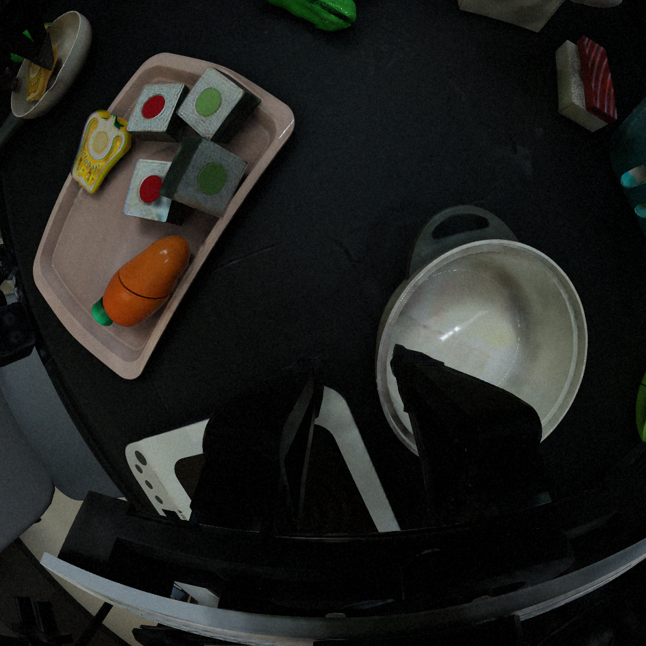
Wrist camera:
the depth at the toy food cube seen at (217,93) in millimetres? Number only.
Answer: 148
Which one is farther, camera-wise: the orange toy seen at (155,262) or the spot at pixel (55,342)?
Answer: spot at pixel (55,342)
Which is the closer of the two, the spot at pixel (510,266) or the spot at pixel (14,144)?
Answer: spot at pixel (510,266)
